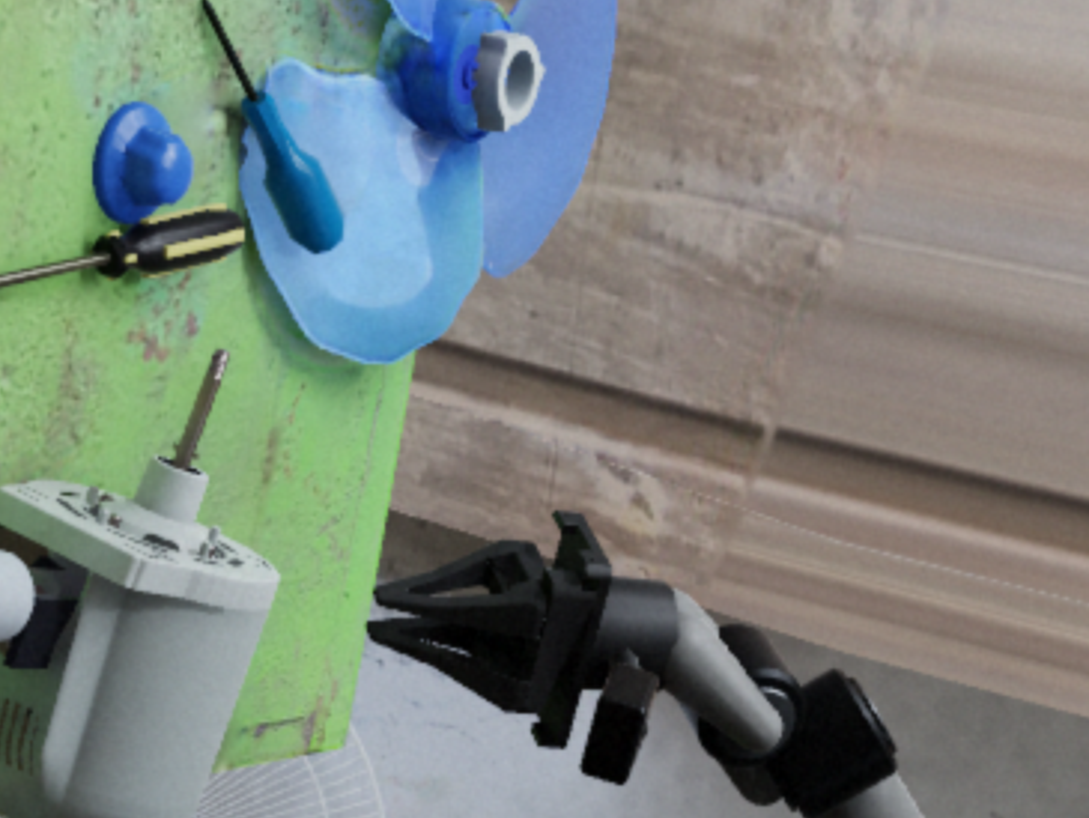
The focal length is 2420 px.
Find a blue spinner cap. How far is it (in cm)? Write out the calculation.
Position in the image: (123, 153)
Edge pixels: (112, 113), (158, 205)
Apparent size = √((158 - 112)² + (205 - 113)²) = 103 px
True size ≈ 4.5 cm
Depth = focal length × true size / apparent size = 2420 × 4.5 / 103 = 105.7 cm
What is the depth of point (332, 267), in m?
1.264
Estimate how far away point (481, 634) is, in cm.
118.6
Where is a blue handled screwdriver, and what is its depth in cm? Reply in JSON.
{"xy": [293, 180], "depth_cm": 119.0}
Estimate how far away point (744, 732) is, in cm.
119.5
